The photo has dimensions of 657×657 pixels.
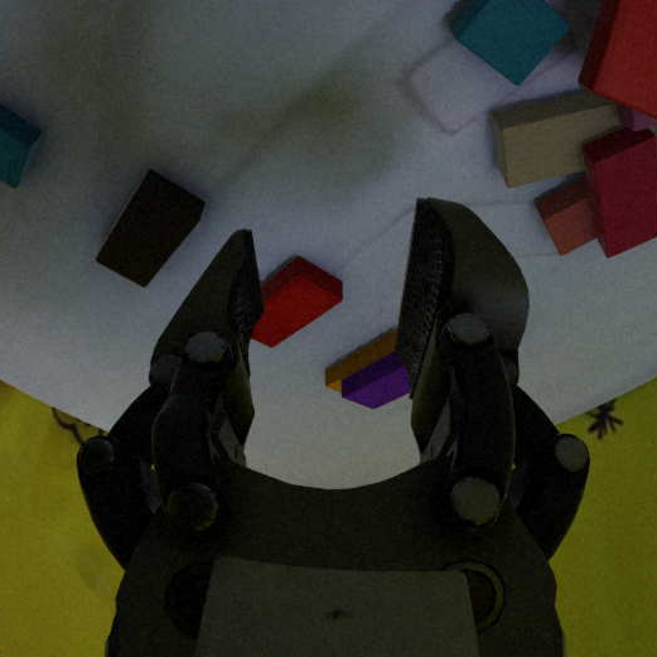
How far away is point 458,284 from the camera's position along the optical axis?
88 millimetres

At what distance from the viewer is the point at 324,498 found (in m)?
0.072

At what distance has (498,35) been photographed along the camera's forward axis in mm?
113

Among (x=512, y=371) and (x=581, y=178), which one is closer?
(x=512, y=371)

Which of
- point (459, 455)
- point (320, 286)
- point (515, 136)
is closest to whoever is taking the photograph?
point (459, 455)

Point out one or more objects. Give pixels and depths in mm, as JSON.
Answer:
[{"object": "crimson block", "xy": [621, 211], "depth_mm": 156}, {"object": "beige block", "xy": [522, 138], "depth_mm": 144}]

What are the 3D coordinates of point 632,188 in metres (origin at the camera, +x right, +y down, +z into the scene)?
(0.121, -0.049, 0.146)

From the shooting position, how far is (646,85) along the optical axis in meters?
0.103

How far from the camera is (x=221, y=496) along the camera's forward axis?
67mm

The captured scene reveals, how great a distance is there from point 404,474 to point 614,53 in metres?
0.129

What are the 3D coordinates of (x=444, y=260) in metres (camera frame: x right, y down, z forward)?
(0.023, -0.013, 0.089)

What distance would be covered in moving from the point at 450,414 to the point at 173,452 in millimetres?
47

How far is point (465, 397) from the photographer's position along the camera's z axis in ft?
0.250

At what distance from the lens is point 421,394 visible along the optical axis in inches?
4.08

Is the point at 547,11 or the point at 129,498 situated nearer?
the point at 129,498

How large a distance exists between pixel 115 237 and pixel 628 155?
0.216m

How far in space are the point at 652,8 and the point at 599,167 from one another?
0.206 feet

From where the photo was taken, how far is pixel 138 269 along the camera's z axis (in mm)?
204
